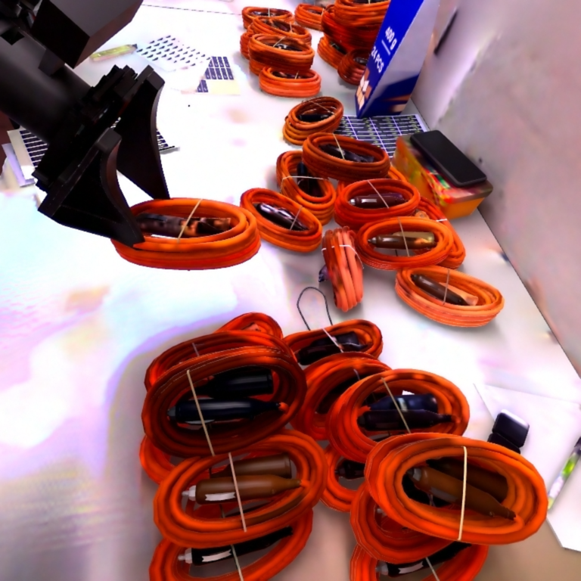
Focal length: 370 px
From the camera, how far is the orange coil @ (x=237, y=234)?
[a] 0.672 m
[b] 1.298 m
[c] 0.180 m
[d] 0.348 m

[d]

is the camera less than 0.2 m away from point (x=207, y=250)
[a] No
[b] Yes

[a]

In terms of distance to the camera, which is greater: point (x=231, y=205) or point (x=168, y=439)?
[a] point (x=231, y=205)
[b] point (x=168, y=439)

[a]

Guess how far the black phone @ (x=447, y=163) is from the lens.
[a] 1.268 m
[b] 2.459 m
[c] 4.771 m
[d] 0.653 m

[d]

